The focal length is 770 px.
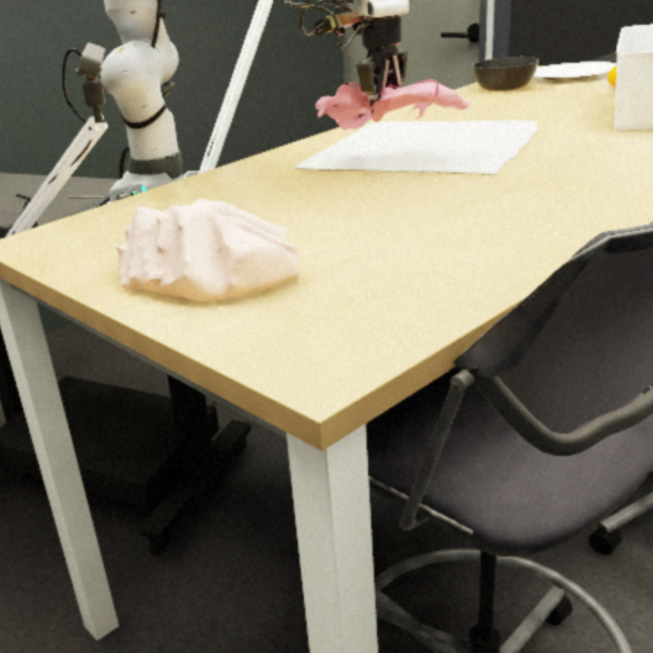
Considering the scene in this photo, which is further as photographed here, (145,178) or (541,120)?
(541,120)

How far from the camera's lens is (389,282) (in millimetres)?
1091

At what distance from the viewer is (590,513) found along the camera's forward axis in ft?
3.53

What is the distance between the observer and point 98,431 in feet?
7.33

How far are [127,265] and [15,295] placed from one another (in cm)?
37.9

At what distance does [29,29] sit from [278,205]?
198.6 cm

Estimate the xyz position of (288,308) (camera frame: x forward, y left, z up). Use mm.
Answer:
(1037, 54, 24)

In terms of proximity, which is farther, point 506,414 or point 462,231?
point 462,231

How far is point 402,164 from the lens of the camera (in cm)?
160.7

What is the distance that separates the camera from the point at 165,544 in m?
2.06

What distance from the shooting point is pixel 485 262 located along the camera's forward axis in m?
1.13

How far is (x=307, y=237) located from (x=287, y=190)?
0.28 meters

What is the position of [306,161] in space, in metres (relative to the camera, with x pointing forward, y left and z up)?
(1.698, 0.050, 0.362)

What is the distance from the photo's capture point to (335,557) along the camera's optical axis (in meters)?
0.88

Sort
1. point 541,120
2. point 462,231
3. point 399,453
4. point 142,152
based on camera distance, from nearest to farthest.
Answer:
1. point 399,453
2. point 462,231
3. point 142,152
4. point 541,120

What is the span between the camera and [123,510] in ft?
7.21

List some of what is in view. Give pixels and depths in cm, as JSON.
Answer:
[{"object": "chair", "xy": [587, 437], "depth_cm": 95.7}, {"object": "white cloth", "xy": [383, 138], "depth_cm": 182.4}, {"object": "light pink cloth", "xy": [171, 249], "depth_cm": 109.4}]
